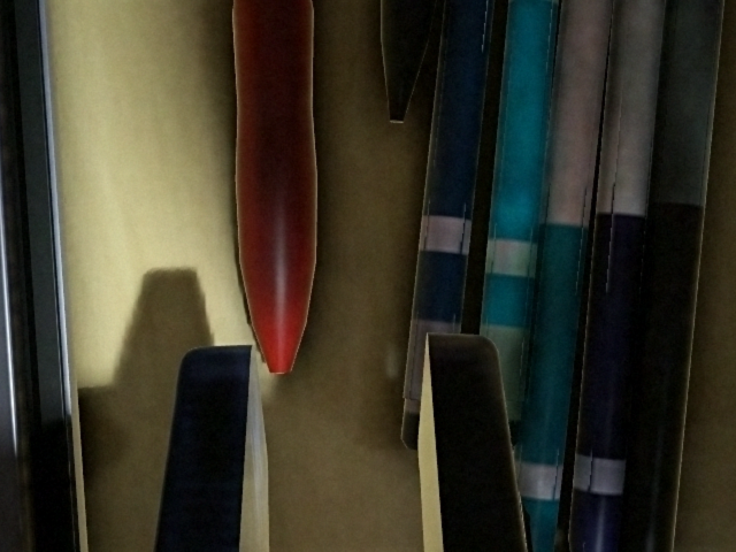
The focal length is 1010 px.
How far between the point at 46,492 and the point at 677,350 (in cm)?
8.8

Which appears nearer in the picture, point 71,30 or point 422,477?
point 422,477

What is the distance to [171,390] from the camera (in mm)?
147

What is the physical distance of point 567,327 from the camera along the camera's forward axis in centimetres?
14.3

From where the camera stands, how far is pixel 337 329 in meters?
0.148

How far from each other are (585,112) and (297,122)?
41mm

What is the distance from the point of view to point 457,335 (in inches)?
3.90

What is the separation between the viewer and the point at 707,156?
0.474ft

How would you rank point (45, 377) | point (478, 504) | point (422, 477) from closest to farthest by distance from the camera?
point (478, 504)
point (422, 477)
point (45, 377)

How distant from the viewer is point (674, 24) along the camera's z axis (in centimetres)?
14.5

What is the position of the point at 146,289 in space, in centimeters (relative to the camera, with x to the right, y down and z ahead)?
(-3.2, 0.2, 14.7)

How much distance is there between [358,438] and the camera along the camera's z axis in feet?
0.486

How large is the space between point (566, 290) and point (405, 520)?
0.041 meters

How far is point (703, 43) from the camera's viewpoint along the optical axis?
0.143 m

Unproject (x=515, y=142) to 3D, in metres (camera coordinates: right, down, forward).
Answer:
(0.021, -0.019, 0.143)

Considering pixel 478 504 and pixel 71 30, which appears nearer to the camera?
pixel 478 504
